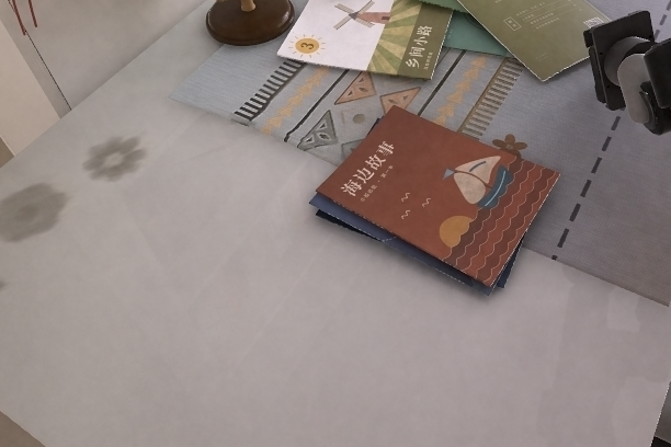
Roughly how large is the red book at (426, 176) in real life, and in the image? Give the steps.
Physical size ≈ 22.4 cm
Edge pixels: (362, 141), (526, 230)
Size in pixels = sqrt((526 - 362)^2 + (230 - 141)^2) = 187 px
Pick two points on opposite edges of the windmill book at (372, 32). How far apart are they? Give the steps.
Physical size ≈ 22.4 cm
Edge pixels: (296, 22), (442, 42)
Size in pixels = sqrt((442 - 296)^2 + (42 - 22)^2) = 147 px
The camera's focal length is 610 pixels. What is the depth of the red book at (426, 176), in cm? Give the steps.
Distance = focal length * physical size / size in pixels = 610 * 22.4 / 187 = 73.1 cm
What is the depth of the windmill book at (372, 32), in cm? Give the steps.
Distance = focal length * physical size / size in pixels = 610 * 22.4 / 147 = 93.0 cm
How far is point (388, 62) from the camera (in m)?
0.858
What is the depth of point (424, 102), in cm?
81.7
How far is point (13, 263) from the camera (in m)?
0.692
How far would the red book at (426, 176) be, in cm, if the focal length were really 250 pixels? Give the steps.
Distance = focal length * physical size / size in pixels = 250 * 22.4 / 187 = 29.9 cm
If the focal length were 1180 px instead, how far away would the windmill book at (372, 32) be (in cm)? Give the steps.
Distance = focal length * physical size / size in pixels = 1180 * 22.4 / 147 = 179.8 cm
